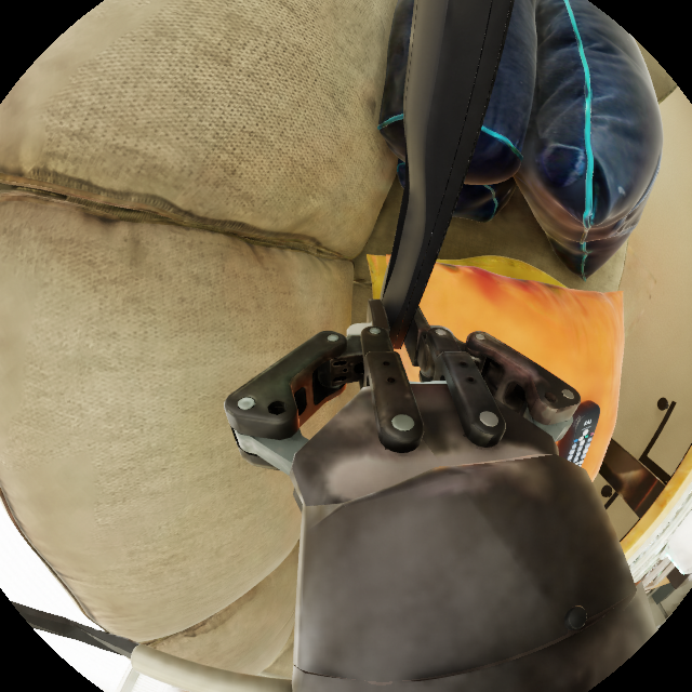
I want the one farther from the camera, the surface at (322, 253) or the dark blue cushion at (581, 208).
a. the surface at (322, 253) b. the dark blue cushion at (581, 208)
a.
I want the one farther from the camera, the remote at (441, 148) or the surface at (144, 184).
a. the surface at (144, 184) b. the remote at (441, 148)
a.
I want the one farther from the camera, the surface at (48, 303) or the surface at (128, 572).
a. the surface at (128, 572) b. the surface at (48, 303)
a.
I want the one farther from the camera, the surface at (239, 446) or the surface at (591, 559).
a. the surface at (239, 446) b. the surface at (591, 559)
a.
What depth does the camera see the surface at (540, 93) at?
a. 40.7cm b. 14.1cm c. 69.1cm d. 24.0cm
b.
